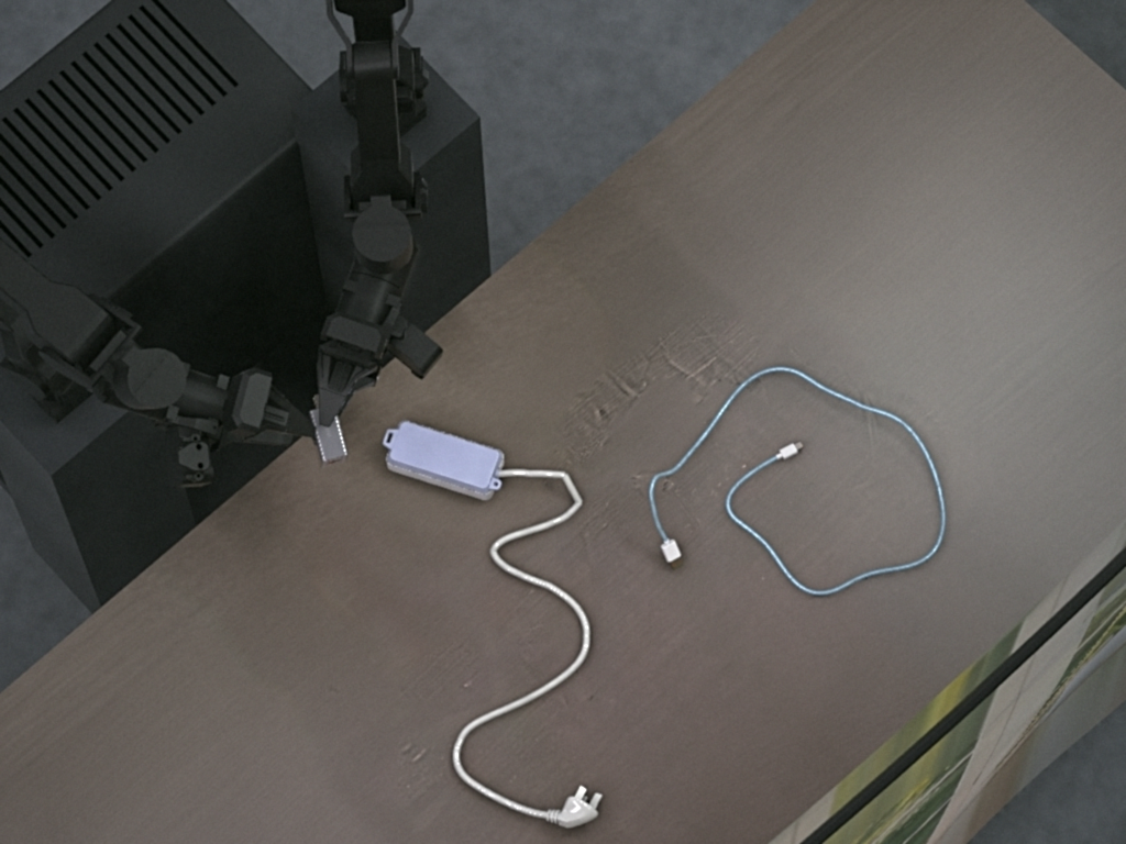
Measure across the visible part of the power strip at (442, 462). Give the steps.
Actual size ≈ 5.3 cm
Edge pixels: (435, 484), (451, 435)
Apparent size = √((451 − 435)² + (484 − 435)²) = 52 px
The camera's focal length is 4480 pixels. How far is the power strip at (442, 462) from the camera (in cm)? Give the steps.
Depth = focal length × actual size ÷ apparent size = 4480 × 5.3 ÷ 52 = 456.6 cm
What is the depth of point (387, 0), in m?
4.29
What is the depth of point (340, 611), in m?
4.50
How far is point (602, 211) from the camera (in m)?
4.63
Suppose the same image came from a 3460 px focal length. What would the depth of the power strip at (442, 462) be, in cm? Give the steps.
Depth = focal length × actual size ÷ apparent size = 3460 × 5.3 ÷ 52 = 352.7 cm
